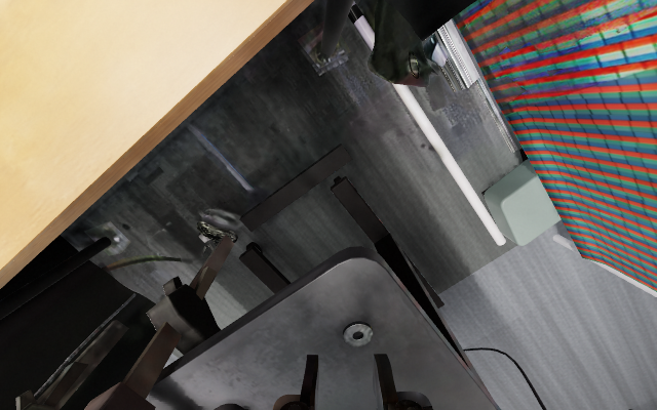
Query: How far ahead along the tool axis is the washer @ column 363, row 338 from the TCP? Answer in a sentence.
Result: The washer @ column 363, row 338 is 34 millimeters ahead.
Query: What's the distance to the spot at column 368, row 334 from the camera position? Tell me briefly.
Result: Roughly 189 millimeters.
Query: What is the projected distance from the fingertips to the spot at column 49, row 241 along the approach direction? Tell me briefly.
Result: The spot at column 49, row 241: 18 millimeters.
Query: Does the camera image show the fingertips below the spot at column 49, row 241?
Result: Yes.
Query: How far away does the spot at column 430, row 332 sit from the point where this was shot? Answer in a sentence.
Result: That's 195 millimeters.
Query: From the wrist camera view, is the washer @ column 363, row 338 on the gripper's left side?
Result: no
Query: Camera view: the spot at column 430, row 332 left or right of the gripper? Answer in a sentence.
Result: It's right for the spot at column 430, row 332.
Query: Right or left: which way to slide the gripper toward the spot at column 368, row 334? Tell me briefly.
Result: Looks like right.
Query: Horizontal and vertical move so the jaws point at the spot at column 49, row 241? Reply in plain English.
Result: Needs 180 millimeters left and 69 millimeters up to point at the spot at column 49, row 241.
